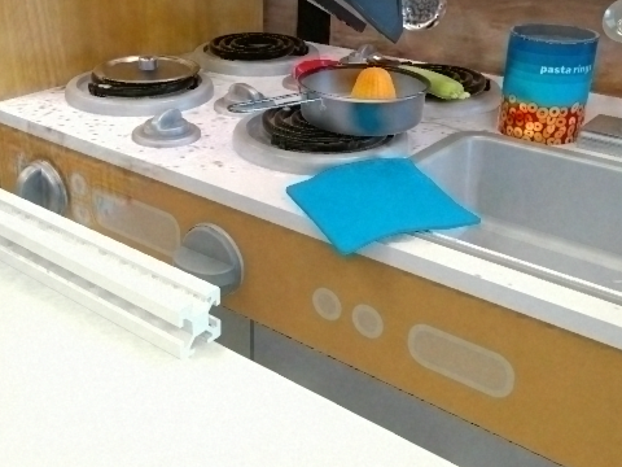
Could you work out the distance between the blue cloth located at 358,203 and pixel 252,1 in centimetres? Just the number.
=> 50.4
how far the silver pot located at 371,117 from the silver lid located at 140,69
Answer in centimetres. Just the number.
=> 25.3
Give me the range from the camera to the silver pot located at 371,117. Answer in centimetres. Just the number.
=> 53.4
